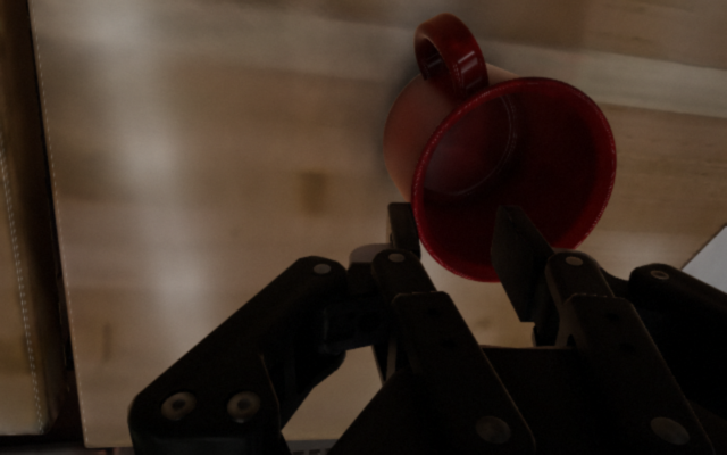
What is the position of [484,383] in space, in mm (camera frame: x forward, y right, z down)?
(78, 19, 24)

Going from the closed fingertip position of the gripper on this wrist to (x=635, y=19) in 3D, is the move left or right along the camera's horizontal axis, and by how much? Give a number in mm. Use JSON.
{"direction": "right", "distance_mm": 115}

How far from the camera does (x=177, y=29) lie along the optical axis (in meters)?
0.229

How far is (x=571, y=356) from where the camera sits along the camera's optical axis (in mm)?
94

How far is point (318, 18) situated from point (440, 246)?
12.3 cm

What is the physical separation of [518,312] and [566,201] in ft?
0.345

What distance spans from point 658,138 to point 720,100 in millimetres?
41

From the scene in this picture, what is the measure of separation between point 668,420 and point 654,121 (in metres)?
0.269

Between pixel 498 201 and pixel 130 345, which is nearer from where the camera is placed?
pixel 498 201

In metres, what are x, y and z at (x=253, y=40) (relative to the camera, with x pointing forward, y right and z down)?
(0.236, -0.052, -0.089)

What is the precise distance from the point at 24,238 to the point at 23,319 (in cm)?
4.9

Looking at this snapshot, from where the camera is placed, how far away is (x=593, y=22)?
26.0 cm

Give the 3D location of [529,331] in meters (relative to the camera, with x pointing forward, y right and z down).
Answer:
(0.346, 0.116, 0.072)

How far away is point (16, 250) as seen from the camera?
261mm

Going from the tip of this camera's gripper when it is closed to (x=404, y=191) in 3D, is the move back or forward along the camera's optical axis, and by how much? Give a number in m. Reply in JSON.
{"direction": "forward", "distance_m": 0.056}

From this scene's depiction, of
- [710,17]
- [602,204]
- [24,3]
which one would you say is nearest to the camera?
[602,204]

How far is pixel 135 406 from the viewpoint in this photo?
7.7cm

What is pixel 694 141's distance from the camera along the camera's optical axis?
0.989ft

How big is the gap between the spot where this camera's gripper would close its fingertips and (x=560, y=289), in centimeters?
6.0

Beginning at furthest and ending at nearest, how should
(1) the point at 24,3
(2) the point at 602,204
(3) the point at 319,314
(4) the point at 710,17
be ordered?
(4) the point at 710,17
(1) the point at 24,3
(2) the point at 602,204
(3) the point at 319,314

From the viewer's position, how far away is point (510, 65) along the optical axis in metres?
0.262

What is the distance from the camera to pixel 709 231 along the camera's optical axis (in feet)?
1.095

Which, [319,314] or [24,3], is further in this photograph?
[24,3]

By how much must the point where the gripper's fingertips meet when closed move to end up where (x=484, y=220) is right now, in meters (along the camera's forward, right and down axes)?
(0.093, 0.034, -0.004)

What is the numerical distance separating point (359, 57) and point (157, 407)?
8.15 inches

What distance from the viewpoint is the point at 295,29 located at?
0.237 metres

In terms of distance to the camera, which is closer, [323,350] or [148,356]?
[323,350]
